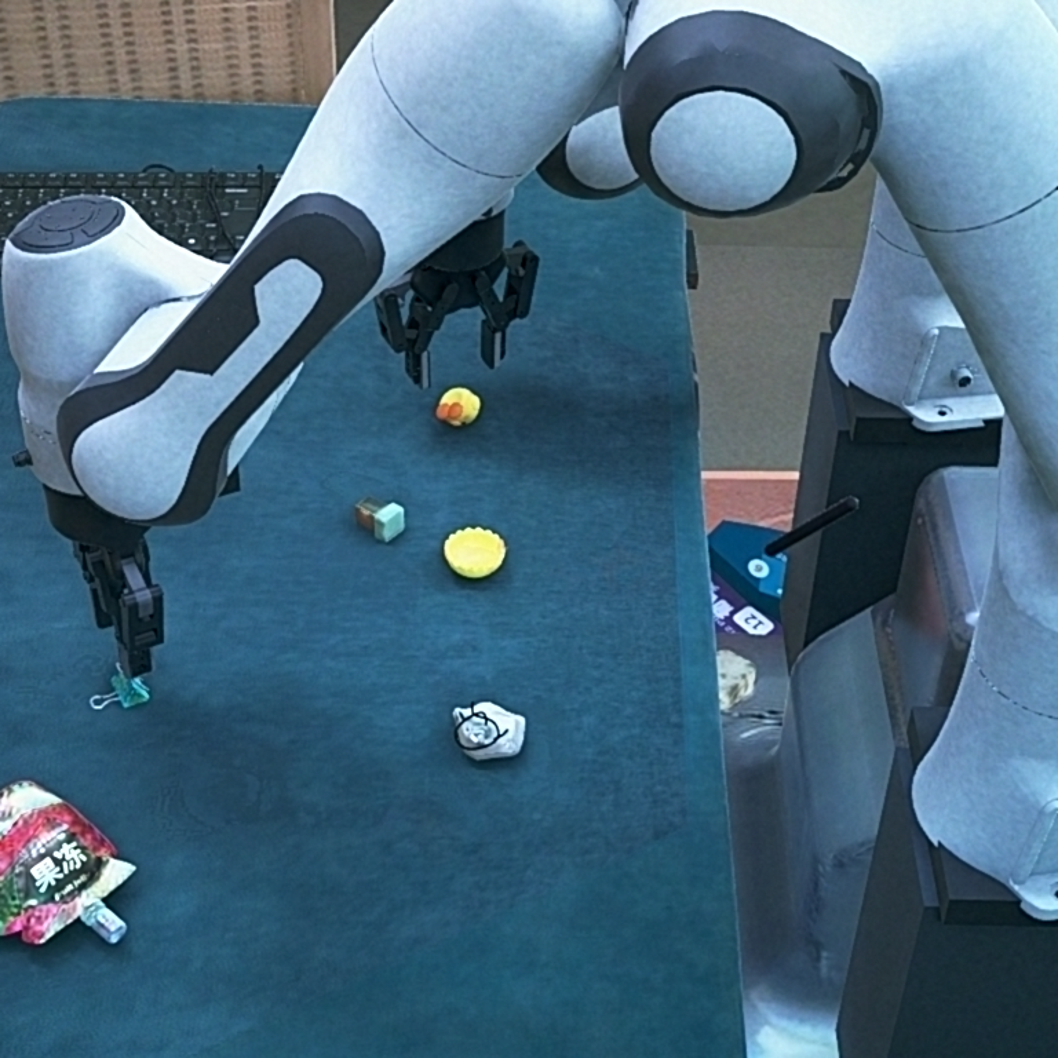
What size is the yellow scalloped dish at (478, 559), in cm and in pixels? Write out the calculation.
Actual span ≈ 4.4 cm
Endpoints: (445, 552), (503, 552)
Span in pixels = 503 − 445 = 58 px
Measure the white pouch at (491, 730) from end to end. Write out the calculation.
Actual span ≈ 4.8 cm
Endpoints: (454, 730), (524, 730)
Span in pixels = 524 − 454 = 70 px
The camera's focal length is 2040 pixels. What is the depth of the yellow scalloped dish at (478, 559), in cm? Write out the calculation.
Depth = focal length × actual span ÷ span in pixels = 2040 × 4.4 ÷ 58 = 154.8 cm
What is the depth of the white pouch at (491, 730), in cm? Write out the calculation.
Depth = focal length × actual span ÷ span in pixels = 2040 × 4.8 ÷ 70 = 139.9 cm
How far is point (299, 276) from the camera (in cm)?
104.6
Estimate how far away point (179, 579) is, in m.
1.536
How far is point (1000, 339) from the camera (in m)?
1.057
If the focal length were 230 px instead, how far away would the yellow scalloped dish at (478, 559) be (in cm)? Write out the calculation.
Depth = focal length × actual span ÷ span in pixels = 230 × 4.4 ÷ 58 = 17.4 cm
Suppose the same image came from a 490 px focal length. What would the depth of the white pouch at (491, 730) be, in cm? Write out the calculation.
Depth = focal length × actual span ÷ span in pixels = 490 × 4.8 ÷ 70 = 33.6 cm
